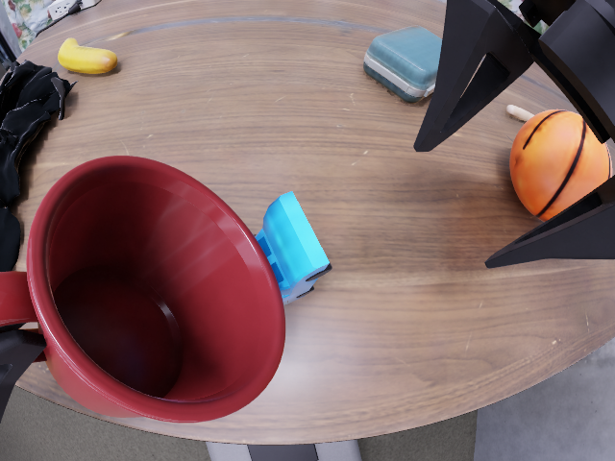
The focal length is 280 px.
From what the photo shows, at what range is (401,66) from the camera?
23.4cm

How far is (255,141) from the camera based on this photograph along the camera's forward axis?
0.22 metres

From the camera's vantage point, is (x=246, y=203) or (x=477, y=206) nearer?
(x=246, y=203)

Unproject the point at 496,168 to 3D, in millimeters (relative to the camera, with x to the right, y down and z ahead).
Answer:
(207, -68, 251)

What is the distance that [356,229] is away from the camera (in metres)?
0.20

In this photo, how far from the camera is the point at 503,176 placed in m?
0.25

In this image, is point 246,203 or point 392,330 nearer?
point 392,330

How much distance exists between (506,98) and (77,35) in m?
0.73

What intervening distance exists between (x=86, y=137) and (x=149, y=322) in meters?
0.22

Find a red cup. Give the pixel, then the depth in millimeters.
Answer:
(135, 258), 125 millimeters

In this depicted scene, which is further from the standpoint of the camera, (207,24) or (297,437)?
(207,24)

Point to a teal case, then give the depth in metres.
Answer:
(394, 59), 0.233 metres

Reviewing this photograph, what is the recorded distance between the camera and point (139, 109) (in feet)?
0.75

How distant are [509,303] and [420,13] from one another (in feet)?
1.68

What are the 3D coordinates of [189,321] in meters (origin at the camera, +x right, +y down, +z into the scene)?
(-0.062, 0.048, 0.132)

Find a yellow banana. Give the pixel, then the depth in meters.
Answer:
(70, 60), 0.220 meters

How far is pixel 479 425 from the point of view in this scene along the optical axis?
0.86m

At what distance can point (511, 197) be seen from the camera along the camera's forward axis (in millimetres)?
240

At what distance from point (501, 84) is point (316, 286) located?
0.16 metres

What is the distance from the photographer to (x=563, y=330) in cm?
19.2
